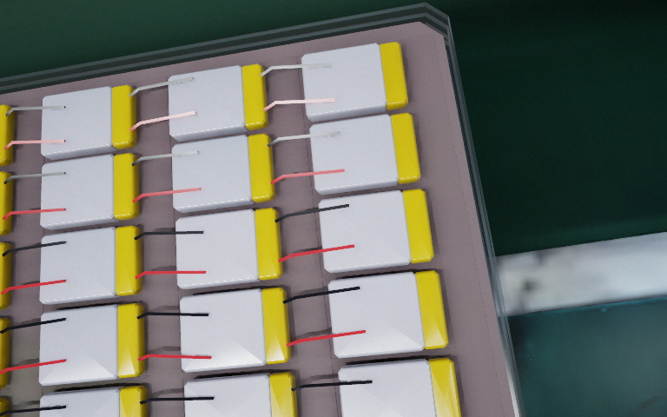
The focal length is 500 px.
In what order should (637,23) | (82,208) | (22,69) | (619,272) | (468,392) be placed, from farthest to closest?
(22,69) > (637,23) > (619,272) > (82,208) > (468,392)

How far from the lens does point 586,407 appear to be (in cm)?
34.9

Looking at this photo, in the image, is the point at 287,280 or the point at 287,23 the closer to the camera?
the point at 287,280

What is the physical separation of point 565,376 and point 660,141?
0.635 feet

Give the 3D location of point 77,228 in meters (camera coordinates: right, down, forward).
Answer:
(-0.076, 0.006, 0.150)

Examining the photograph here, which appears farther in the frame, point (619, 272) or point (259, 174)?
point (619, 272)

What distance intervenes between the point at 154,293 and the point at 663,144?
1.298ft

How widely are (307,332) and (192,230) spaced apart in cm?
4.3

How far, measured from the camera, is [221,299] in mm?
135

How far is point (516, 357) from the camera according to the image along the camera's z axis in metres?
0.361

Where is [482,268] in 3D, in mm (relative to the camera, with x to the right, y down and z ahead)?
(39, 16, 132)

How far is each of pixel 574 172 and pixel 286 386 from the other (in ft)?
1.103

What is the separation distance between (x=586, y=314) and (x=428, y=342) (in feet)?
0.936

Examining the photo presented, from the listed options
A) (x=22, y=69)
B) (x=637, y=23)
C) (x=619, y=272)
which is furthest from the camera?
(x=22, y=69)

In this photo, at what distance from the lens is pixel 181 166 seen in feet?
0.475

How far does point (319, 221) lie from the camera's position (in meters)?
0.141

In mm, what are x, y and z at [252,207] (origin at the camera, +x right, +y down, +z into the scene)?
(-23, 0, 144)

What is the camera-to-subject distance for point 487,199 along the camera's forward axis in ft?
1.295

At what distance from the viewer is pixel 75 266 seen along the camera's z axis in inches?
5.63

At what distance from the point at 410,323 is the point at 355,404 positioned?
0.024 metres

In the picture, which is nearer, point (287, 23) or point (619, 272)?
point (619, 272)

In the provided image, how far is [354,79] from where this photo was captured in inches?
5.64

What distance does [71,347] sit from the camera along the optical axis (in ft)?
0.453
